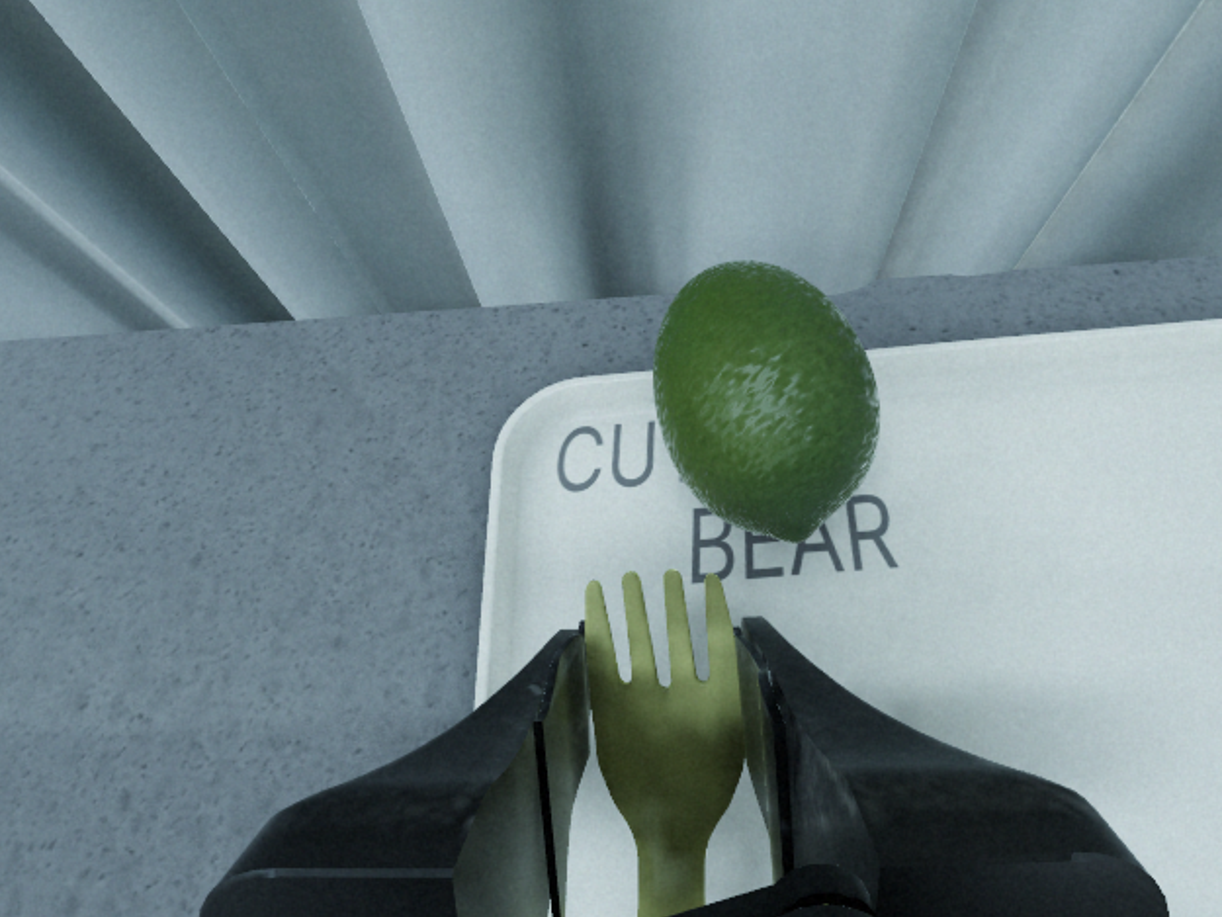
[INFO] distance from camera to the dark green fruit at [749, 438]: 15.2cm.
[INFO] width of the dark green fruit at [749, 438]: 7.5cm.
